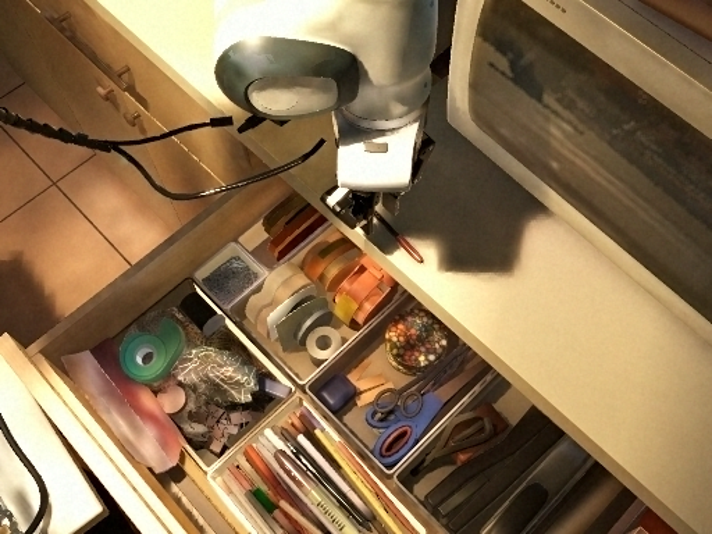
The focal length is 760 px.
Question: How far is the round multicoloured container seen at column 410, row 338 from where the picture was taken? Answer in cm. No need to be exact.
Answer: Approx. 99 cm

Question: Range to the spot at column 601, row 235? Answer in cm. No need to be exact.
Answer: Approx. 80 cm

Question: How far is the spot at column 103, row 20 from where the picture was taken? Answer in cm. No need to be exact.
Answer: Approx. 112 cm

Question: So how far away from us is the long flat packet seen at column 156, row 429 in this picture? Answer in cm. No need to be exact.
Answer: Approx. 92 cm

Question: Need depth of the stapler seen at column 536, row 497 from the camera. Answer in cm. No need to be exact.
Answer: Approx. 86 cm

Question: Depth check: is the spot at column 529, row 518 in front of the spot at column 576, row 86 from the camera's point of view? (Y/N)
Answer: N

